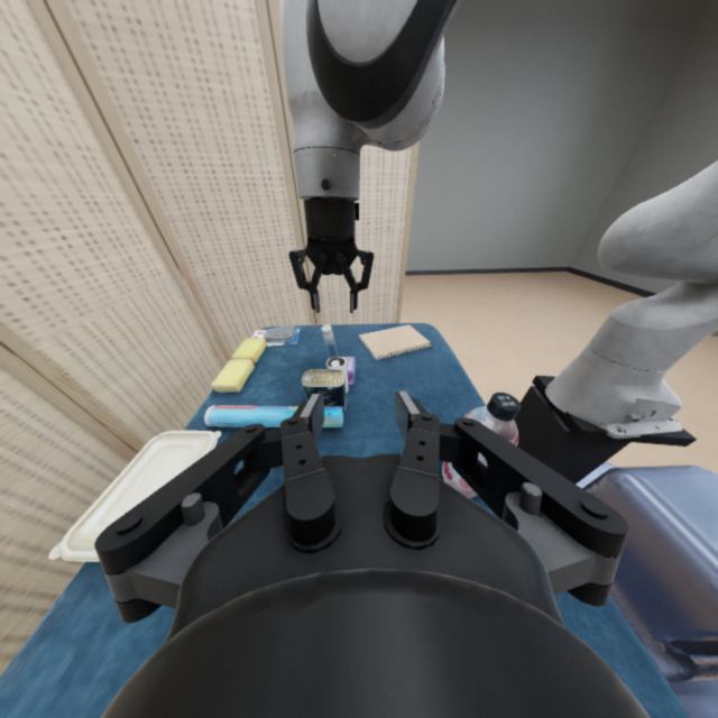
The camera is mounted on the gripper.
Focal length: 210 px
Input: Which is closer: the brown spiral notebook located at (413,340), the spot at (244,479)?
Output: the spot at (244,479)
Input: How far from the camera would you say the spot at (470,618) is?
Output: 0.8 in
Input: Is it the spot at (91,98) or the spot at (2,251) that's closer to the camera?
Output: the spot at (2,251)
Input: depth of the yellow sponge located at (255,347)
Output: 26.8 in
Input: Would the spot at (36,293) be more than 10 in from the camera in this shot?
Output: yes
